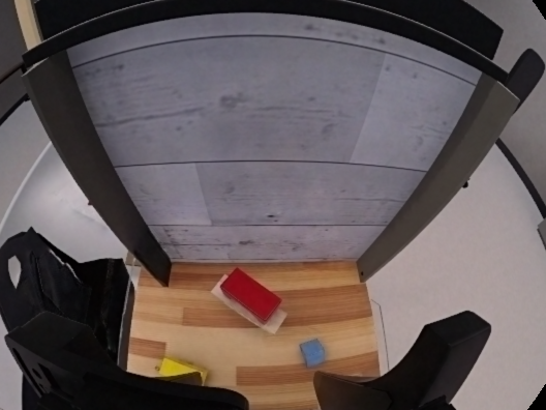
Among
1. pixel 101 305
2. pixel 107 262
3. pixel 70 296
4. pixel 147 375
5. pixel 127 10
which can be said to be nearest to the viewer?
pixel 127 10

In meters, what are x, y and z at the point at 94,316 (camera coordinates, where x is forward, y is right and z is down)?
(0.351, -0.372, 0.238)

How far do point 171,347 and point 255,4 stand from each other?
15.72 inches

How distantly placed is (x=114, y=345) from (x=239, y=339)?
361mm

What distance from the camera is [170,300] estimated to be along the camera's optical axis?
329mm

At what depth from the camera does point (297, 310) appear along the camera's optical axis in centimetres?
34.0

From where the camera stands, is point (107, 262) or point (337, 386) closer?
point (337, 386)

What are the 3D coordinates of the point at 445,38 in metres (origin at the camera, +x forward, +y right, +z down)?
(0.089, 0.107, -0.100)

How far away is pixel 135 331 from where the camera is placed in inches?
11.37

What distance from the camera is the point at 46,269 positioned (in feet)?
0.991

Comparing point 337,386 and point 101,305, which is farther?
point 101,305

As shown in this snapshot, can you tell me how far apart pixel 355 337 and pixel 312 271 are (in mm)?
133

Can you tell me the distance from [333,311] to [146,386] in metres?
0.364

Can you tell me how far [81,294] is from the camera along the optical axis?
0.296m

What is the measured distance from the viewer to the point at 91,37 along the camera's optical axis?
77 mm

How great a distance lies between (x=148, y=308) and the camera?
0.316m

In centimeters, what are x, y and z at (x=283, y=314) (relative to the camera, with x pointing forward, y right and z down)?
(24.4, 1.3, 12.3)

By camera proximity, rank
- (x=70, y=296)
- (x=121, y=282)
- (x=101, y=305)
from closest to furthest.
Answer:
(x=70, y=296) < (x=101, y=305) < (x=121, y=282)

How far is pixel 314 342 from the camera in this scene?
0.305m

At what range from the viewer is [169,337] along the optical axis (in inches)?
11.57

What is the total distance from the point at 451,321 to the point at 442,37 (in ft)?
0.489

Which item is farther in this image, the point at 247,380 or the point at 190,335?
the point at 190,335

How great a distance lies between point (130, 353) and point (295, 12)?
440mm
